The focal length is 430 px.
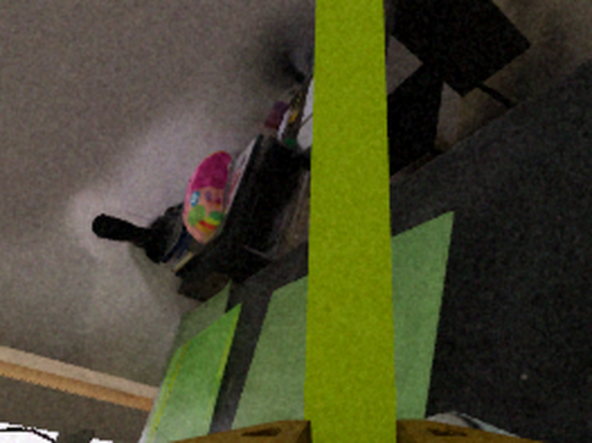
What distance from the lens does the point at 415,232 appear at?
37.6 centimetres

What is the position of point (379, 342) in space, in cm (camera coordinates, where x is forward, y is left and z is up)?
(8.2, -1.7, -2.4)

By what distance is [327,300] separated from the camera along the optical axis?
0.090 m

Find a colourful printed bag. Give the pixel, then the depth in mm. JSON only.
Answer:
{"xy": [208, 187], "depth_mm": 863}

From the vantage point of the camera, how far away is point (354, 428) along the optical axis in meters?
0.076

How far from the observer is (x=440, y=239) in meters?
0.340

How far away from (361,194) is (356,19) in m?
0.052

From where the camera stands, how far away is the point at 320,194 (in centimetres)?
10.2

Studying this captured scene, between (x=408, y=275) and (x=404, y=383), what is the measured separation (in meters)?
0.095

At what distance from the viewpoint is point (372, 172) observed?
3.95 inches

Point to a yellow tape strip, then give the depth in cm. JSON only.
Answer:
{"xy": [359, 248], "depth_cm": 9.3}

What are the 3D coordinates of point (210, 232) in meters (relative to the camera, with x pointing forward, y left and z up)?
(0.879, 0.156, -0.030)

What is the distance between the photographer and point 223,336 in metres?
0.711

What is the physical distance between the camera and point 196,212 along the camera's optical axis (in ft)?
2.814

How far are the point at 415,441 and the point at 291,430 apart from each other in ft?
0.065
